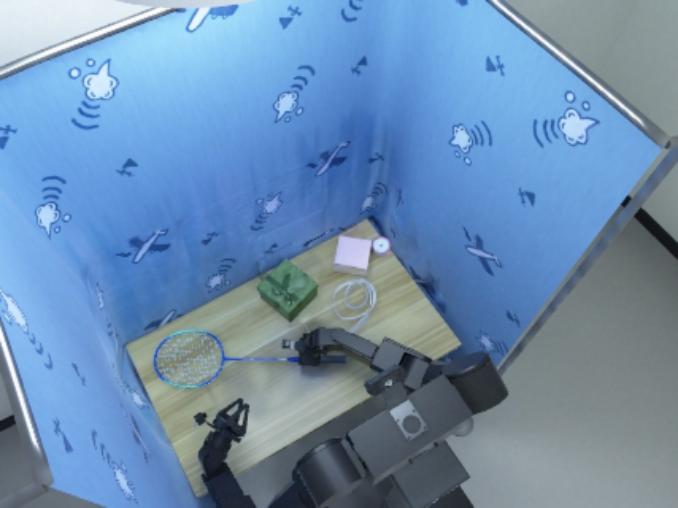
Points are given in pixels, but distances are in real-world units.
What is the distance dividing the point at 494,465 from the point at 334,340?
1.21 m

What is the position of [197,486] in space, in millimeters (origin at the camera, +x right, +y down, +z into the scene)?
(-439, 721, 1779)

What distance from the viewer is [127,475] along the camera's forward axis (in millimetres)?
1106

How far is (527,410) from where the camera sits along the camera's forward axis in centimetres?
266.3

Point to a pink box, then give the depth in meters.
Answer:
[346,254], 2.124 meters

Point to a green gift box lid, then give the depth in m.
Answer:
[300,286], 2.017 m

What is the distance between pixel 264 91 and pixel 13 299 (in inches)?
30.75

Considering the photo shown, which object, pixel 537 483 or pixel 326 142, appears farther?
pixel 537 483

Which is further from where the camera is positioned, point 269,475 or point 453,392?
point 269,475

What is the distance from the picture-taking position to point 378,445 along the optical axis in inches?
49.20

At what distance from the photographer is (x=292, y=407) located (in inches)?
75.13

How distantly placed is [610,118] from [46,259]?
1183 millimetres

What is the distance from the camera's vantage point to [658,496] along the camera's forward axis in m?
2.49

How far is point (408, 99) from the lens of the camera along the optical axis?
163.4 centimetres

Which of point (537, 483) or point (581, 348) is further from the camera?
point (581, 348)

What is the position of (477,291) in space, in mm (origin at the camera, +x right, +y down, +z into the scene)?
(427, 116, 1812)

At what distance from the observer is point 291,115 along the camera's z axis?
156.7cm

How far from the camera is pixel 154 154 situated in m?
1.41

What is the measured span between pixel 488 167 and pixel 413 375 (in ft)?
2.08
